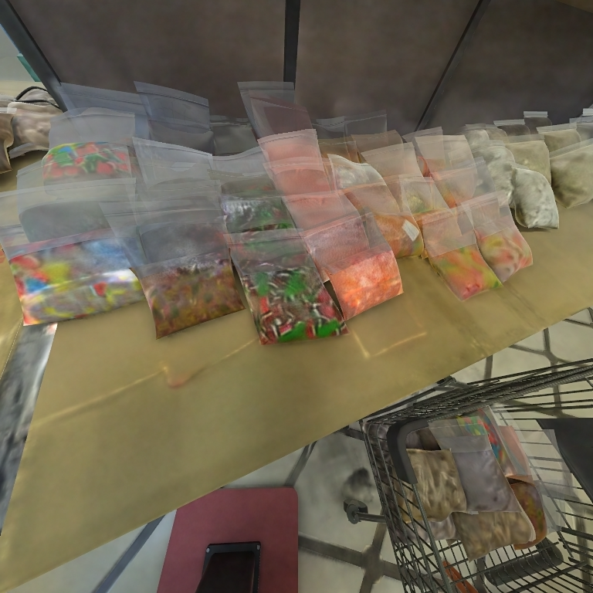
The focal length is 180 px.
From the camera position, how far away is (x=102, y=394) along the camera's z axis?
212 mm

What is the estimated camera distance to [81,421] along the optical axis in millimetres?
198

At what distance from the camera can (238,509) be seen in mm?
715

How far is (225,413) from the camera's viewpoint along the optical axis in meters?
0.22

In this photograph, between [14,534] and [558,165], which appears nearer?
[14,534]

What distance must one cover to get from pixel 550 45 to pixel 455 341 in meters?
1.10

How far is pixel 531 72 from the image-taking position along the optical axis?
0.65 metres

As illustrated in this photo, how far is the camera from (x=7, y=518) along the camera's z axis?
160 millimetres

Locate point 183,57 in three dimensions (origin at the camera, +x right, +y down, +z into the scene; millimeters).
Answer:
(-238, -503, 382)

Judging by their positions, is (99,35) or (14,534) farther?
(99,35)

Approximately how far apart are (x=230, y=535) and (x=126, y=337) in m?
0.94

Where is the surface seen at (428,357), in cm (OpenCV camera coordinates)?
(20.5, 9.5, 28.1)

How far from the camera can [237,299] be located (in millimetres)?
277

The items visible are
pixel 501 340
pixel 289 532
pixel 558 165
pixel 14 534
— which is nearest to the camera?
pixel 14 534

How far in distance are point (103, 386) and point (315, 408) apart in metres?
0.26

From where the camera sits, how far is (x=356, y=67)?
0.48m

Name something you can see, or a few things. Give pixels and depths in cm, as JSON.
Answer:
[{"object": "grey metal shopping cart", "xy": [354, 510], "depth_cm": 69.7}]

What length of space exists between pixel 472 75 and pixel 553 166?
394mm
